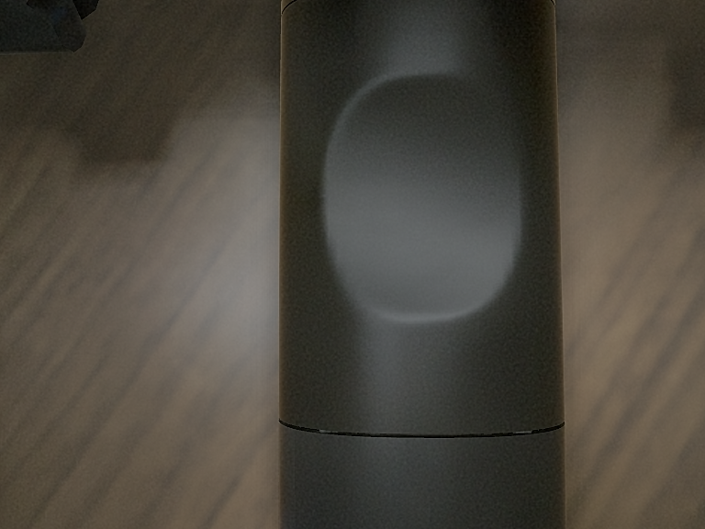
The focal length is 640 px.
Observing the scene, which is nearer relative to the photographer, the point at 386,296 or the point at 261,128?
the point at 386,296

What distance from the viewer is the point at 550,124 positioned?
9.0 cm

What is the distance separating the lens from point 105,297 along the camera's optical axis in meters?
0.106

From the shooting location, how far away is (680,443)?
0.102m

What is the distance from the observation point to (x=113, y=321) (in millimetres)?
106

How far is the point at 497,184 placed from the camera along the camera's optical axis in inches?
3.40

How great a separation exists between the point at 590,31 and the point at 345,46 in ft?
0.149

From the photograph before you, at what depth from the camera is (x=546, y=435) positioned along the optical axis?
86 mm

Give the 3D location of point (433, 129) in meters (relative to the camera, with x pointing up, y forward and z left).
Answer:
(0.018, 0.086, -0.011)

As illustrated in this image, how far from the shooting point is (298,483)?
87 mm

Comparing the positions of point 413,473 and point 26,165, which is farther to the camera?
point 26,165

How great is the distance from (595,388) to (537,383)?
0.023 meters

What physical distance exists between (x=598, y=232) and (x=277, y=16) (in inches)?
2.52

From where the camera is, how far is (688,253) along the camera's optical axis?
0.339 feet

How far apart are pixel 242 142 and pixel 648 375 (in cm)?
7.6

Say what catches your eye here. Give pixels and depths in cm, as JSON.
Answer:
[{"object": "black remote", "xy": [387, 323], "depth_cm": 8.3}]

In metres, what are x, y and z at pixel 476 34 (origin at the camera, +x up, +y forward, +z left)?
(0.031, 0.085, -0.017)
